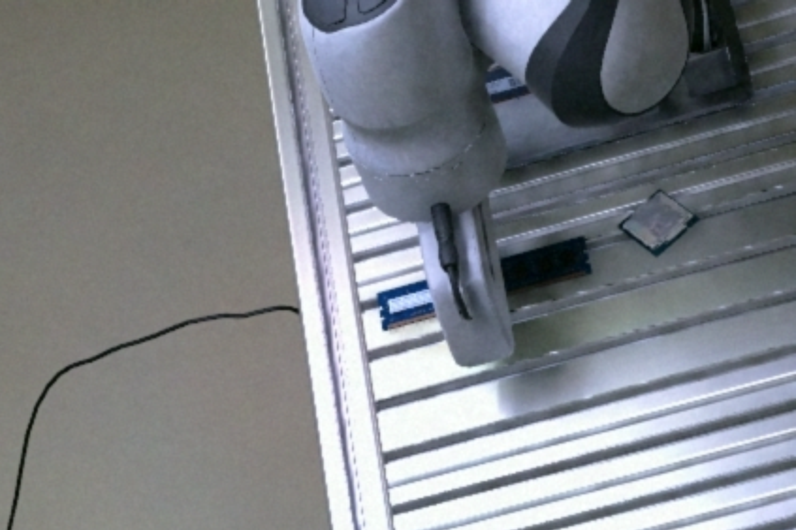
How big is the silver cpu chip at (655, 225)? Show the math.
Actual span ≈ 3.6 cm
Opposite edges: (638, 243), (678, 203)
Span in the image = √((678 - 638)² + (243 - 203)²) = 57 px
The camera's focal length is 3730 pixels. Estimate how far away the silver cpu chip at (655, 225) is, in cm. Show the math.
Distance = focal length × actual span / span in the image = 3730 × 3.6 / 57 = 235.6 cm
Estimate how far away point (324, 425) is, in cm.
226.2
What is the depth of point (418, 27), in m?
2.057
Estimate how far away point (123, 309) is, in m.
3.442
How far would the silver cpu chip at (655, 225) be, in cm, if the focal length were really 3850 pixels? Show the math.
Distance = focal length × actual span / span in the image = 3850 × 3.6 / 57 = 243.2 cm
